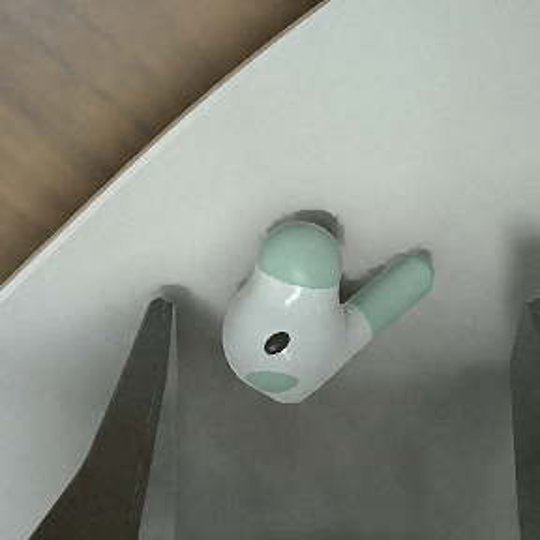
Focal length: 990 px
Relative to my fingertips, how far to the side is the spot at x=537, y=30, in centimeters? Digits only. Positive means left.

-2.2

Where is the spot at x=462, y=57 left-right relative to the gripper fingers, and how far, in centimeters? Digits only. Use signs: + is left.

-1.3

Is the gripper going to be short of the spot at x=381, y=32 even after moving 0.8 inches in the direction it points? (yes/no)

no

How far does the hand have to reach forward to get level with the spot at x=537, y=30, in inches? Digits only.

0.6

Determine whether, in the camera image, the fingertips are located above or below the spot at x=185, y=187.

below

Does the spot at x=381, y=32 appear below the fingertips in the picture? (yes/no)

no

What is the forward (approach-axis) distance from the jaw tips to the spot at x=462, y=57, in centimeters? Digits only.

1.2

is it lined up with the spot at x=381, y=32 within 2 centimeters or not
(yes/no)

no

